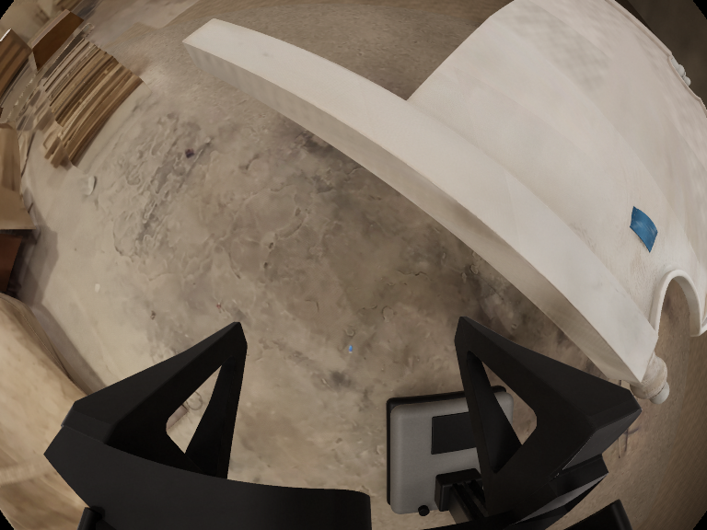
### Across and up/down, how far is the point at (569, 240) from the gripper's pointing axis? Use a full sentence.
The in-plane displacement from the gripper axis to the point at (569, 240) amounts to 304mm right and 51mm down.

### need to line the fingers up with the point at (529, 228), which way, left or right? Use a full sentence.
The point at (529, 228) lies to the gripper's right.

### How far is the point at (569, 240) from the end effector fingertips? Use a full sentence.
The distance from the fingertips to the point at (569, 240) is 376mm.

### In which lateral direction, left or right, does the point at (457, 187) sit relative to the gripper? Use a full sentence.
To grasp the point at (457, 187), the jaws have to slide right.

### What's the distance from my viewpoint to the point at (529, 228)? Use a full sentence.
From the lens, the point at (529, 228) is about 338mm away.

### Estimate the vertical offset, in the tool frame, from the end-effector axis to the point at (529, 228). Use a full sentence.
The gripper's vertical error to the point at (529, 228), expressed in its own frame, is 41mm down.

